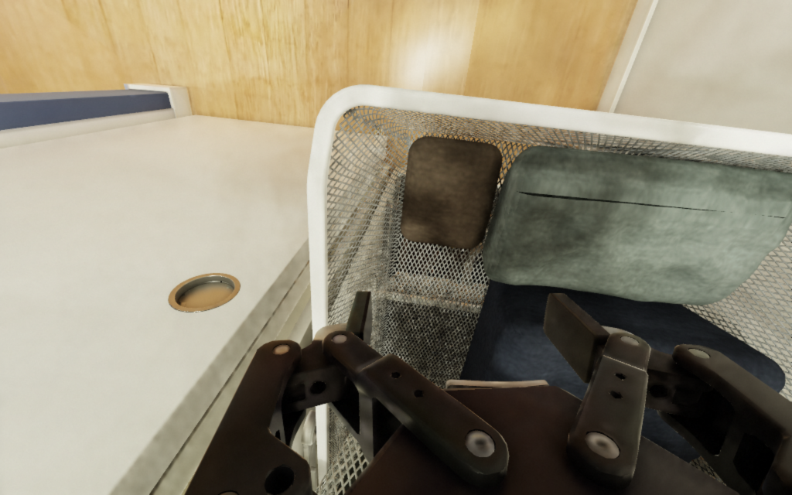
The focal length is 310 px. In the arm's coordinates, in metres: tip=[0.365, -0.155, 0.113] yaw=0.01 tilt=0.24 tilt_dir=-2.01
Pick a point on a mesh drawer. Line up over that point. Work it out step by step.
Mesh drawer: at (564, 118)
Going straight down, the gripper lands at: (446, 199)
Offset right in the image ≈ 0.059 m
Offset up in the image ≈ 0.082 m
Image right, in the arm's axes = (cos(yaw), sin(yaw)) = (cos(0.01), sin(0.01)) = (1.000, 0.010)
Image up, in the arm's axes = (-sin(yaw), cos(yaw)) = (-0.010, 1.000)
Move = offset right × image right + offset up × image up = 0.059 × (1.000, 0.010) + 0.082 × (-0.010, 1.000) = (0.058, 0.083) m
Goal = tip + move = (0.365, -0.155) + (0.058, 0.083) = (0.423, -0.072) m
Distance to move = √(0.058² + 0.083²) = 0.101 m
Lined up to begin with (within 0.02 m)? 0.101 ≥ 0.02, so no
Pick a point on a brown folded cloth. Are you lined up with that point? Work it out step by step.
Brown folded cloth: at (463, 199)
Going straight down, the gripper lands at: (446, 199)
Offset right in the image ≈ 0.017 m
Offset up in the image ≈ 0.000 m
Image right, in the arm's axes = (cos(yaw), sin(yaw)) = (cos(0.01), sin(0.01)) = (1.000, 0.010)
Image up, in the arm's axes = (-sin(yaw), cos(yaw)) = (-0.010, 1.000)
Move = offset right × image right + offset up × image up = 0.017 × (1.000, 0.010) + 0.000 × (-0.010, 1.000) = (0.017, 0.000) m
Goal = tip + move = (0.365, -0.155) + (0.017, 0.000) = (0.382, -0.155) m
Distance to move = √(0.017² + 0.000²) = 0.017 m
Lined up (within 0.02 m)? 0.017 < 0.02, so yes
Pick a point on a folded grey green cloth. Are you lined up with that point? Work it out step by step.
Folded grey green cloth: at (587, 245)
Going straight down, the gripper lands at: (446, 199)
Offset right in the image ≈ 0.124 m
Offset up in the image ≈ -0.026 m
Image right, in the arm's axes = (cos(yaw), sin(yaw)) = (cos(0.01), sin(0.01)) = (1.000, 0.010)
Image up, in the arm's axes = (-sin(yaw), cos(yaw)) = (-0.010, 1.000)
Move = offset right × image right + offset up × image up = 0.124 × (1.000, 0.010) + (-0.026) × (-0.010, 1.000) = (0.124, -0.025) m
Goal = tip + move = (0.365, -0.155) + (0.124, -0.025) = (0.489, -0.180) m
Distance to move = √(0.124² + (-0.025)²) = 0.126 m
Lined up (within 0.02 m)? 0.126 ≥ 0.02, so no
